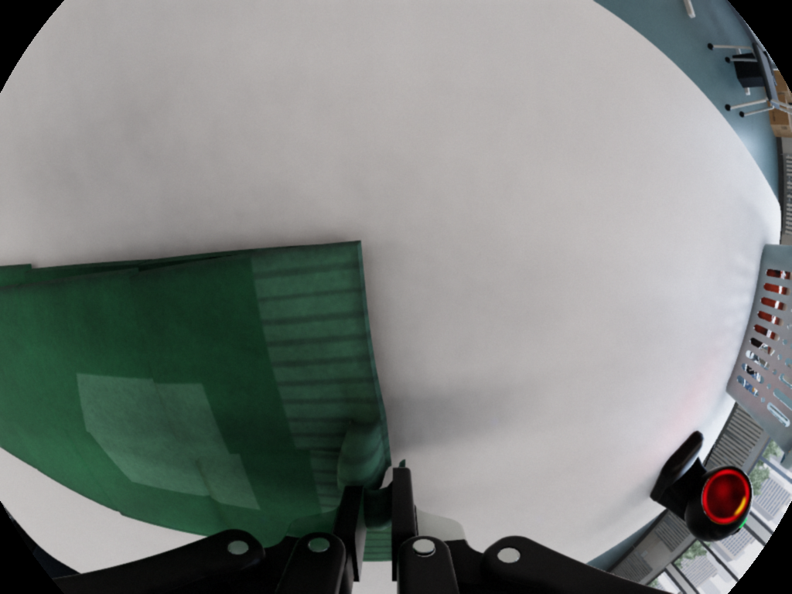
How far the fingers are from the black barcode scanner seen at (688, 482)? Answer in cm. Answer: 41.9 cm
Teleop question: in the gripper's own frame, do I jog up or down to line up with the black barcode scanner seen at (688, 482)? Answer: down
